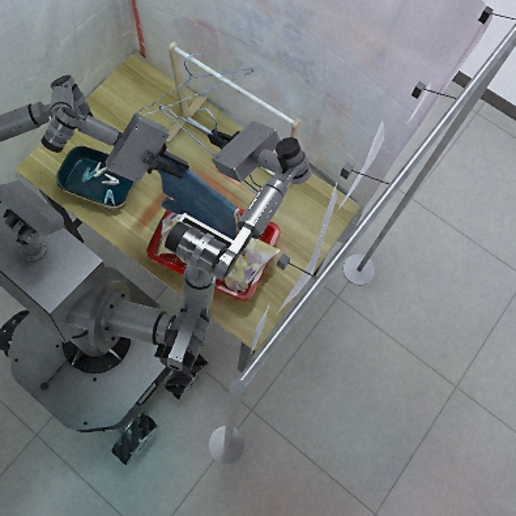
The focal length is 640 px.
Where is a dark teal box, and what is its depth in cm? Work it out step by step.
Location: (77, 162)
Opposite edges: (61, 163), (132, 190)
Span in the image = √((132 - 61)² + (190 - 163)²) = 76 px
True span ≈ 25.6 cm
Distance from the camera = focal length × true span / span in the image = 640 × 25.6 / 76 = 215.6 cm
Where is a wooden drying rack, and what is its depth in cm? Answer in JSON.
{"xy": [175, 58], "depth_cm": 186.1}
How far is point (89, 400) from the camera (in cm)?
225.0
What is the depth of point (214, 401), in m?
2.56
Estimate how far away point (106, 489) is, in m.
2.42
